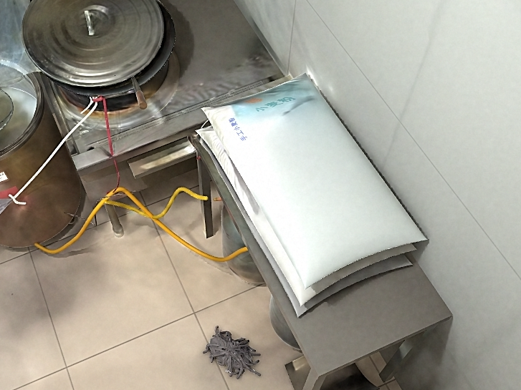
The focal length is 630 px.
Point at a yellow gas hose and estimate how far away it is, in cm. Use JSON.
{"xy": [130, 194], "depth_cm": 250.6}
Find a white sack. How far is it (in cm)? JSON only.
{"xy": [322, 227], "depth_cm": 182.8}
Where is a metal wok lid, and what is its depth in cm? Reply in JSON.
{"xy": [110, 33], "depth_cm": 229.4}
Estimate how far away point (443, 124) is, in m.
1.568
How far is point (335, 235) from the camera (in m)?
1.817
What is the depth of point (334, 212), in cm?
185.1
